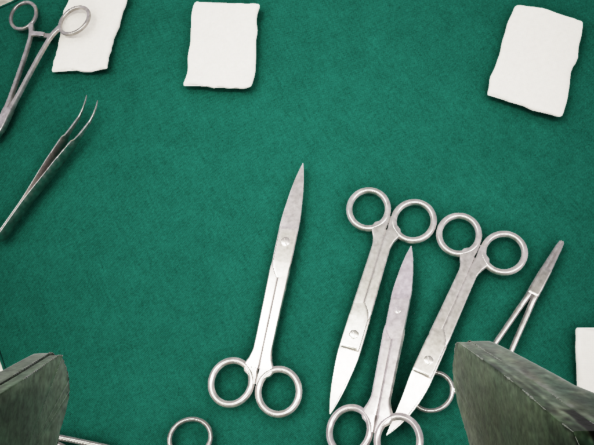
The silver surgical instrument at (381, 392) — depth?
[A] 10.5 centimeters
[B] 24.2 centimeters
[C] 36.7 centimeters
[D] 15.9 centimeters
[C] 36.7 centimeters

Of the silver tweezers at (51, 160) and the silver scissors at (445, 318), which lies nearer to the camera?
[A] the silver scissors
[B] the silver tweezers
[A] the silver scissors

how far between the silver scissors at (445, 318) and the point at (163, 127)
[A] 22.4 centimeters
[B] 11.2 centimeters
[A] 22.4 centimeters

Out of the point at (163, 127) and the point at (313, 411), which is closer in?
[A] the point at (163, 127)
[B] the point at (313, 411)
[B] the point at (313, 411)

